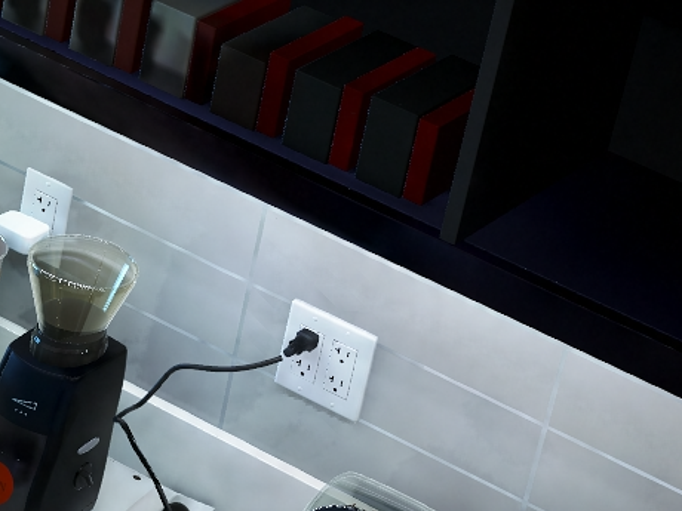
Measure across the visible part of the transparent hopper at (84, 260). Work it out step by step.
True span ~ 12.7 cm
Edge pixels: (29, 247), (137, 274)
Apparent span = sqrt((137 - 29)**2 + (274 - 247)**2) = 111 px
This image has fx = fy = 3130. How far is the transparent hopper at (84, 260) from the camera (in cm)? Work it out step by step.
Distance from the camera = focal length * true span / apparent span = 3130 * 12.7 / 111 = 358.1 cm
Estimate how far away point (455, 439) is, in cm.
356.7
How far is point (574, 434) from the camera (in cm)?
347.2
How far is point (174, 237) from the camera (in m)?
3.705
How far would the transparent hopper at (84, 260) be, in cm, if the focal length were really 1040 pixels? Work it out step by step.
Distance from the camera = focal length * true span / apparent span = 1040 * 12.7 / 111 = 119.0 cm
